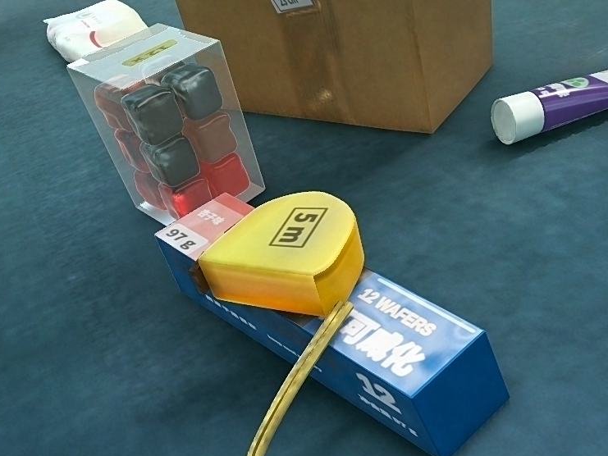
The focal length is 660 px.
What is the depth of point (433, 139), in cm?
52.5
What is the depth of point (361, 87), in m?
0.527
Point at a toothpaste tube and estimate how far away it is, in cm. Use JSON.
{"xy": [571, 96], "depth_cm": 48.9}
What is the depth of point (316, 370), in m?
0.350
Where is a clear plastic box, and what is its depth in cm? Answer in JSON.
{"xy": [174, 127], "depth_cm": 43.4}
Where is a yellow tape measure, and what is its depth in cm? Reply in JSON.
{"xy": [266, 268], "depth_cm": 31.7}
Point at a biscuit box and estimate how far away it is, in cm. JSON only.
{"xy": [419, 375], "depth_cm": 29.4}
